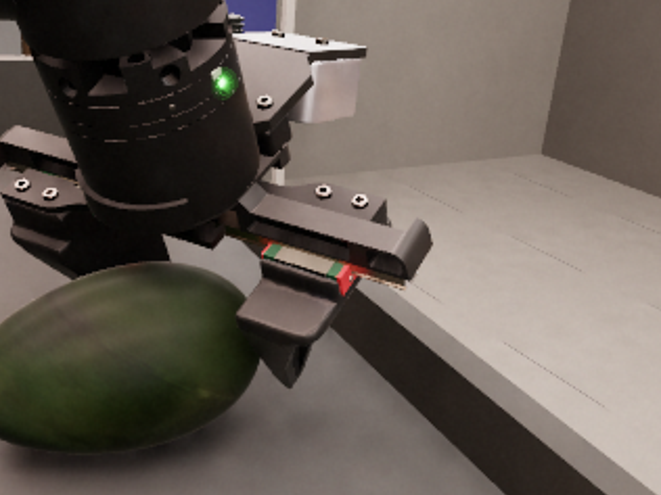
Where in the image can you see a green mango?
[132, 368]

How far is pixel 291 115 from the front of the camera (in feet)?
0.991

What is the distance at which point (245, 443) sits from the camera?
0.300 m

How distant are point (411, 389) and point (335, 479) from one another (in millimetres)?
62

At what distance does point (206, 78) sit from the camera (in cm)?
22.6

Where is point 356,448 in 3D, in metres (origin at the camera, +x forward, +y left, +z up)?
(0.304, -0.010, -0.076)

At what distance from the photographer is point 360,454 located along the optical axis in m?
0.300

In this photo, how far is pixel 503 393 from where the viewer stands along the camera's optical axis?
11.47 inches

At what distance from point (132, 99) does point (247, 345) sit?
0.100 metres

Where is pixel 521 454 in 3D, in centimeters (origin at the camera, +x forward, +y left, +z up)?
(27.5, -6.5, -7.1)

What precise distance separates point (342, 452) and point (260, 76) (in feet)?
0.458

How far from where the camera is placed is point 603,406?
1878 mm

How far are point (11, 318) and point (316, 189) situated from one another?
10.9cm

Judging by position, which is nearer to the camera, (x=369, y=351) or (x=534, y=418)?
(x=534, y=418)

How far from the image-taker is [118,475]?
27.7cm

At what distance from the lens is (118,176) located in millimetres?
237

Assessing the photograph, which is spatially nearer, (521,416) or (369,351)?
(521,416)
